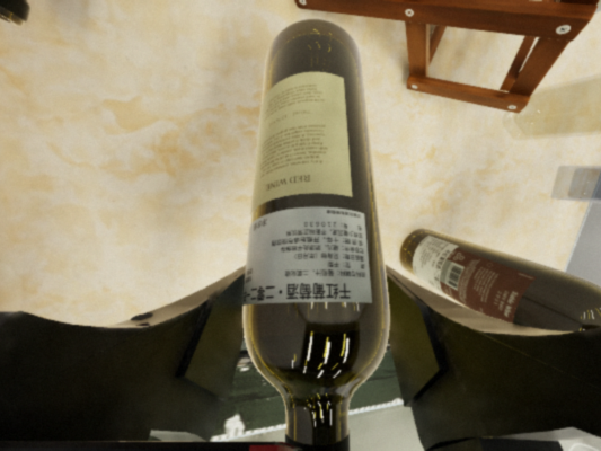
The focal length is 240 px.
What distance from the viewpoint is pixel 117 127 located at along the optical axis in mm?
230

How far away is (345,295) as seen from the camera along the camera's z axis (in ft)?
0.31

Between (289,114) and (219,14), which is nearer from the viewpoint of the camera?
(289,114)

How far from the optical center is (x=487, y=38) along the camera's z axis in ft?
1.02

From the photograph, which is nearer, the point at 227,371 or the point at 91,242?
the point at 227,371

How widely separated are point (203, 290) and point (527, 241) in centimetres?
57.5

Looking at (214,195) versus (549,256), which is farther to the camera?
(549,256)

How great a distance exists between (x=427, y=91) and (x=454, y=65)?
2.89 inches

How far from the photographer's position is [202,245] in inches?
10.85

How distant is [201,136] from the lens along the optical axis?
0.25m

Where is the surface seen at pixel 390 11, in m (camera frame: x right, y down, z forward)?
(0.077, -0.181, 0.201)

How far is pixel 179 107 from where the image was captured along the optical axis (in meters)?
0.24

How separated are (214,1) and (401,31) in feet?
0.68

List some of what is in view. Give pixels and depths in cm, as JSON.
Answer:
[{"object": "dark wine bottle", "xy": [329, 173], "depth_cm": 11.3}]

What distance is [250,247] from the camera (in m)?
0.12

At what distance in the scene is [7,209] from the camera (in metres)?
0.22

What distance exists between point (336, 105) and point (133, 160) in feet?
0.69

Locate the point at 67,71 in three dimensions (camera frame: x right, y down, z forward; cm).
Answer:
(-19.3, -12.9, 21.2)
